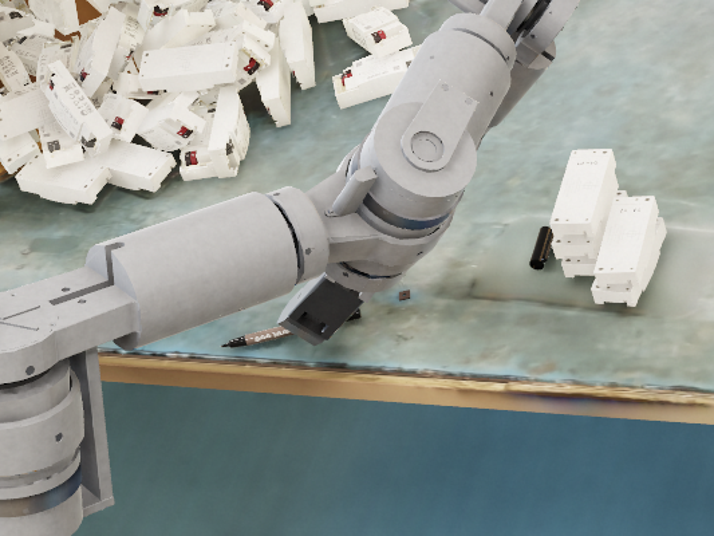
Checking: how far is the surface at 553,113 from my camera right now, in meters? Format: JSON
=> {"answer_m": 2.78}
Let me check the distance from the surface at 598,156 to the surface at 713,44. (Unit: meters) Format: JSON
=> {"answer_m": 0.24}
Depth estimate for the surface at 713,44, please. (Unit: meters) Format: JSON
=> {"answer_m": 2.78}
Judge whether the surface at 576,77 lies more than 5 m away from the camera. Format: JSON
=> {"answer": false}
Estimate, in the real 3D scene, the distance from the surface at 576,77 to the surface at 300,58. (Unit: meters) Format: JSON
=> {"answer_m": 0.27}
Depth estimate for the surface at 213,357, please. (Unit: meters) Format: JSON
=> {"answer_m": 2.67}
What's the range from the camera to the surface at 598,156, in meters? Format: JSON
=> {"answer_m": 2.61}
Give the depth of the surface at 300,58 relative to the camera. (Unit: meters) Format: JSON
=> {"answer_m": 2.88}
